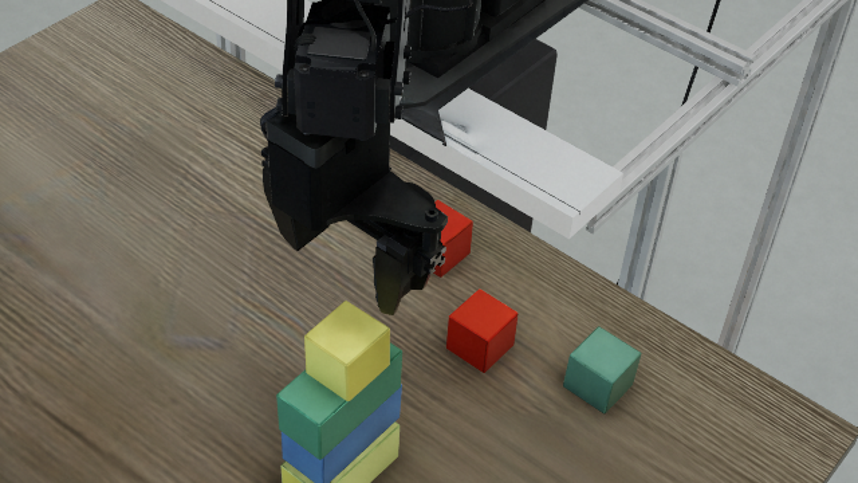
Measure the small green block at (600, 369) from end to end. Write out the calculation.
Physical span ≈ 4.0 cm
Endpoints: (581, 398), (621, 339)
Span in the image = √((621 - 581)² + (398 - 339)²) = 71 px
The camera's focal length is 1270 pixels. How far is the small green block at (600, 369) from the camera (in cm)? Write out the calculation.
Distance from the camera = focal length × physical span / span in the image = 1270 × 4.0 / 71 = 71.5 cm
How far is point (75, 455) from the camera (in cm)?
68.1
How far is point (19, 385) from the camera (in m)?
0.711
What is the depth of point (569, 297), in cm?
77.8
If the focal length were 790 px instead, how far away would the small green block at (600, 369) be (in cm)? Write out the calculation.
Distance from the camera = focal length × physical span / span in the image = 790 × 4.0 / 71 = 44.5 cm
